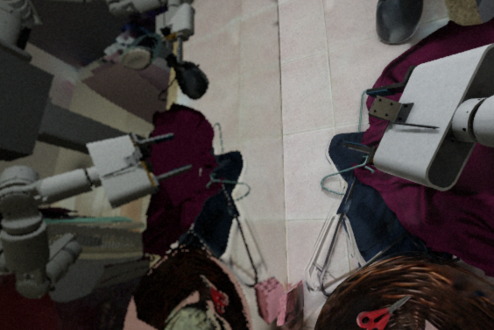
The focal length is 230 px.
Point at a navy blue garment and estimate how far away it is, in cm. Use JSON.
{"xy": [371, 225], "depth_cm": 52.4}
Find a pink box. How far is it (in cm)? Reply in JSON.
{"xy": [289, 299], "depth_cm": 48.9}
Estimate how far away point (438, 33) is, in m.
0.58
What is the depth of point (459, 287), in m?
0.45
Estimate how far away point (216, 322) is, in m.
0.32
